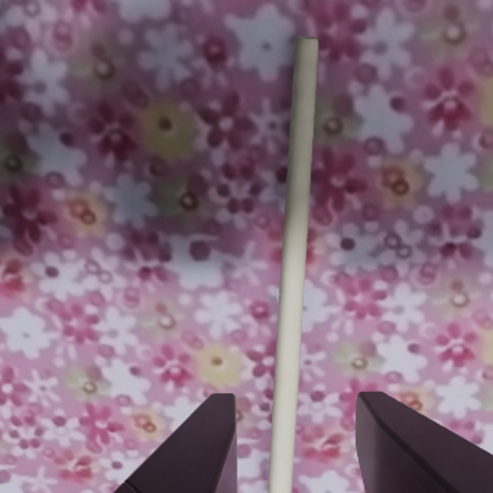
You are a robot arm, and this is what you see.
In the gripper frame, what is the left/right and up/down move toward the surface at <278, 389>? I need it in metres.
Right by 0.001 m / down by 0.019 m

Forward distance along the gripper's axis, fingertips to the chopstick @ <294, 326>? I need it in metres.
0.043 m

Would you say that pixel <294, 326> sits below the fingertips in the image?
Nope

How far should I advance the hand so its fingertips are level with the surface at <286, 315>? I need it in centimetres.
4.3 cm

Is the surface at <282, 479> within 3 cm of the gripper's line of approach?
Nope

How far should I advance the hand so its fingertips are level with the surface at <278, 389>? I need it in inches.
1.9 in

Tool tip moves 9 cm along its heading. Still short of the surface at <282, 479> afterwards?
Nope

